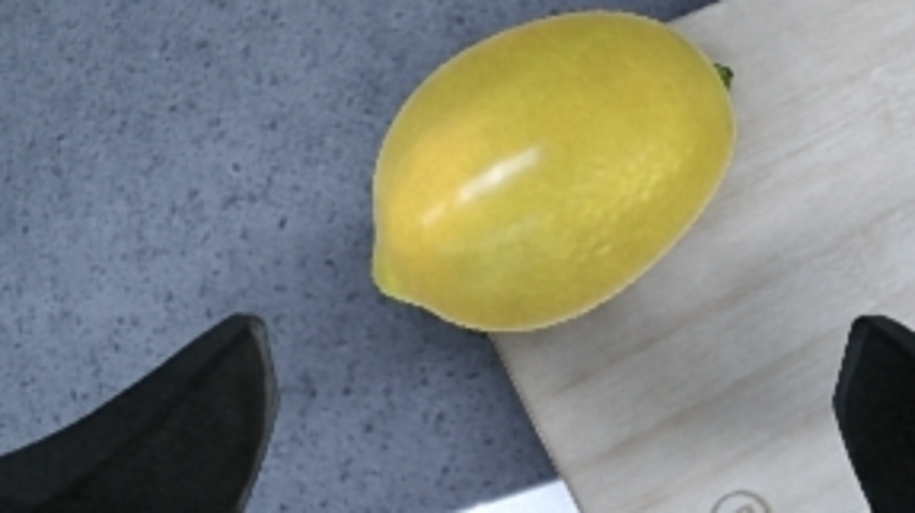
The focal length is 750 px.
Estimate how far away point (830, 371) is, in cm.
19.7
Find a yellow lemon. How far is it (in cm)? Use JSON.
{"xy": [626, 116], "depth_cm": 14.2}
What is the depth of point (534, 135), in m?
0.14
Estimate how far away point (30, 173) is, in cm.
22.1
